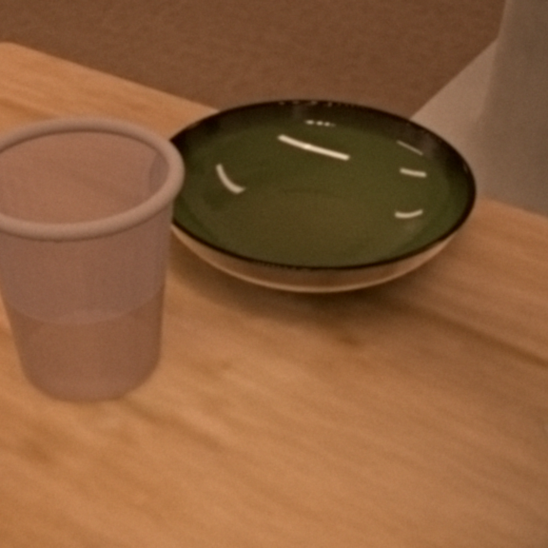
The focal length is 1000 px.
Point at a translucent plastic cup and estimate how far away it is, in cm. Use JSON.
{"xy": [44, 226], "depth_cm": 43.5}
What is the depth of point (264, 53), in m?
1.884
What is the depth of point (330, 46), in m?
1.907
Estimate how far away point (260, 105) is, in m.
0.687
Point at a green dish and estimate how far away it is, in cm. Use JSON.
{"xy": [282, 165], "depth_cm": 68.5}
